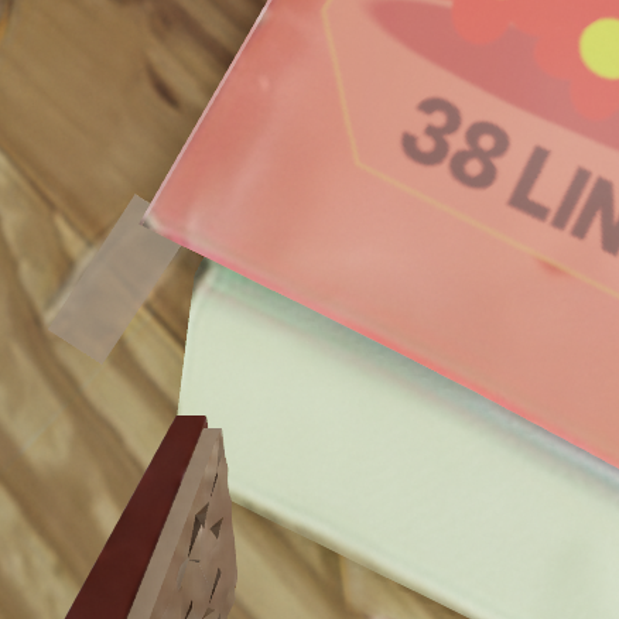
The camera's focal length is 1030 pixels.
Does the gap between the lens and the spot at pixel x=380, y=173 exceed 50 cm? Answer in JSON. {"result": false}
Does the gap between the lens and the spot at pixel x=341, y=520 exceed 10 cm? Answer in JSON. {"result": true}
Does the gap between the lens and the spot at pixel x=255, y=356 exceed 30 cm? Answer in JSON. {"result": false}
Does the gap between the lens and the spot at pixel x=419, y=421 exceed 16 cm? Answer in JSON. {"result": true}
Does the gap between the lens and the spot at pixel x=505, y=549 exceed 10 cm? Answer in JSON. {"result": true}
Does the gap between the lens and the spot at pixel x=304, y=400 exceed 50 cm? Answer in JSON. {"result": false}
